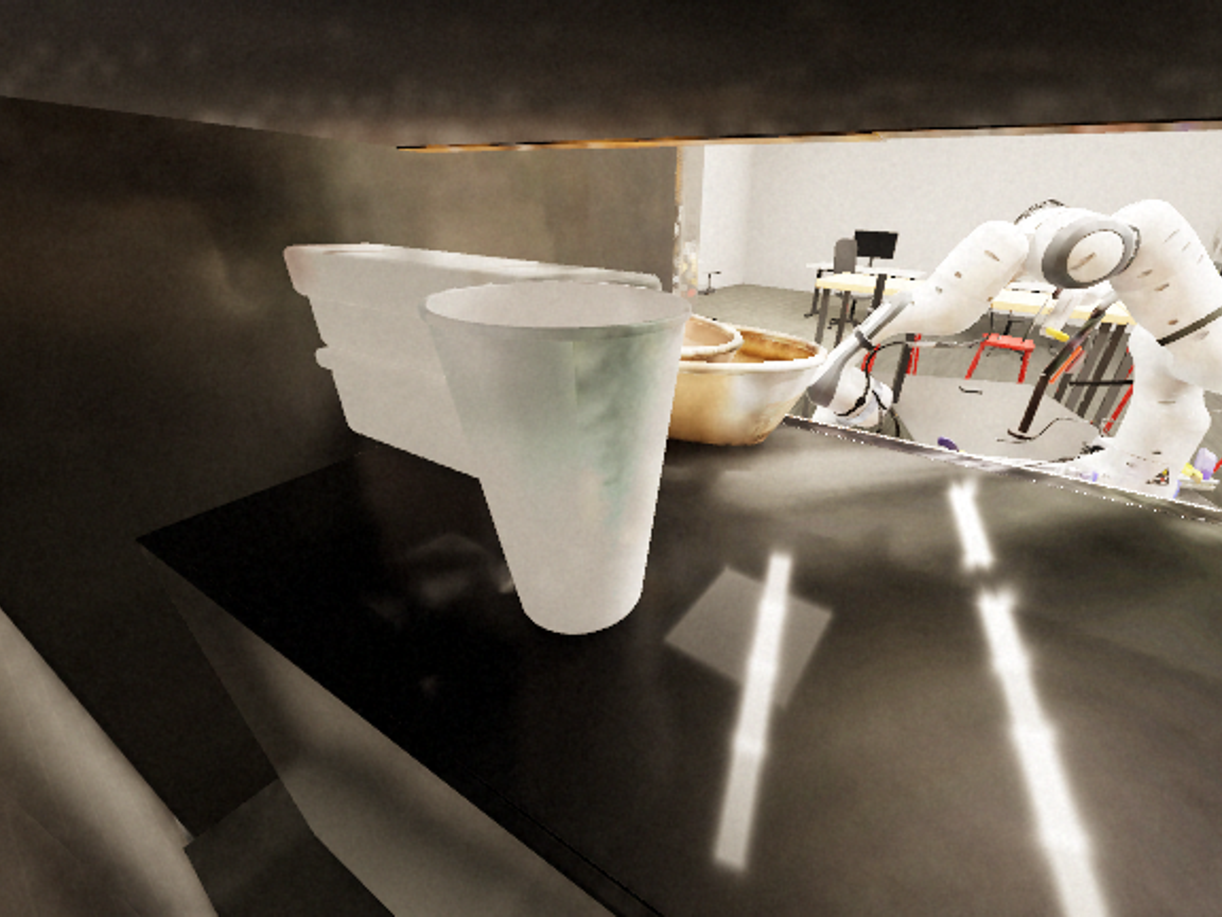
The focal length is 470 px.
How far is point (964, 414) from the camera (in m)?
1.483
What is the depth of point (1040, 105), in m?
0.136
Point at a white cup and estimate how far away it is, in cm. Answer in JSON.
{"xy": [595, 389], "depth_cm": 13.6}
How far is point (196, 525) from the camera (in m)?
0.252
